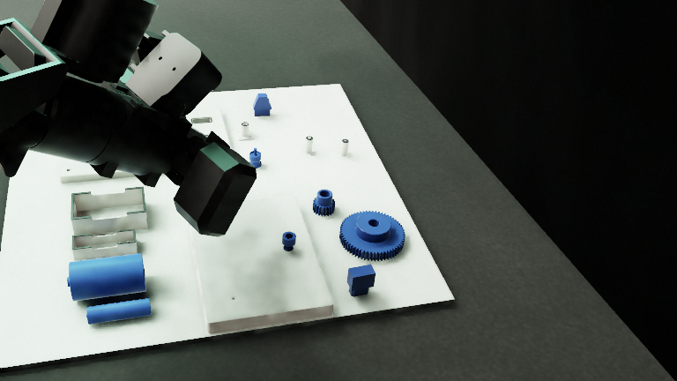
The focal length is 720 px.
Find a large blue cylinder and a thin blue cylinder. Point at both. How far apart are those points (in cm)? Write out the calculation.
Large blue cylinder: pixel (85, 280), depth ~ 58.5 cm
Thin blue cylinder: pixel (104, 311), depth ~ 57.9 cm
Difference in the image plane ~ 3.0 cm
Depth difference = 58.5 - 57.9 = 0.6 cm
Total distance = sqrt(difference in the image plane**2 + depth difference**2) = sqrt(3.0**2 + 0.6**2) = 3.1 cm
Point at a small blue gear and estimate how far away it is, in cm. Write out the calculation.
Pixel: (327, 202)
Edge pixels: (323, 188), (323, 214)
Apparent size = 214 - 188 = 26 px
Actual size ~ 2.6 cm
Distance from the camera = focal length * actual size / apparent size = 720 * 2.6 / 26 = 72.0 cm
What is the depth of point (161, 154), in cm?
55.0
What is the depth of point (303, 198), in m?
0.735
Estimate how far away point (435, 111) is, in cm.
90.4
